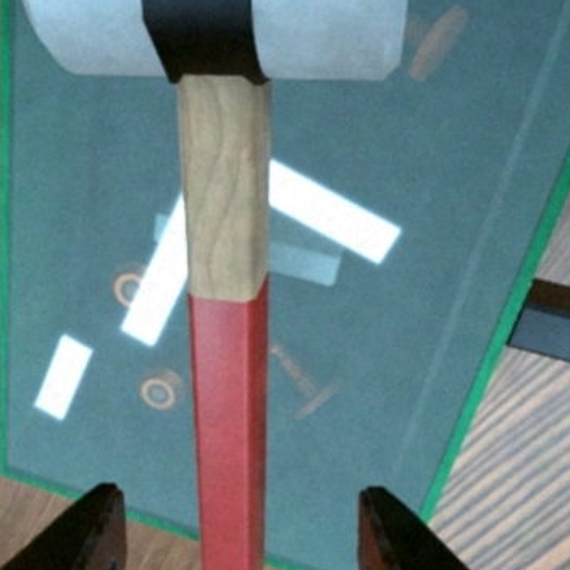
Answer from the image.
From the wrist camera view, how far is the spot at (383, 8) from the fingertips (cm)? 8.7cm
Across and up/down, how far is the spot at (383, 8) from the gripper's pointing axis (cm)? right: 2.3cm / up: 7.5cm
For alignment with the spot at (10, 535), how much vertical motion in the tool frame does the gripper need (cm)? down: 23.0cm
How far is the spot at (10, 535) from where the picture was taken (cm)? 38.8cm
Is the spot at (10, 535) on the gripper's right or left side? left
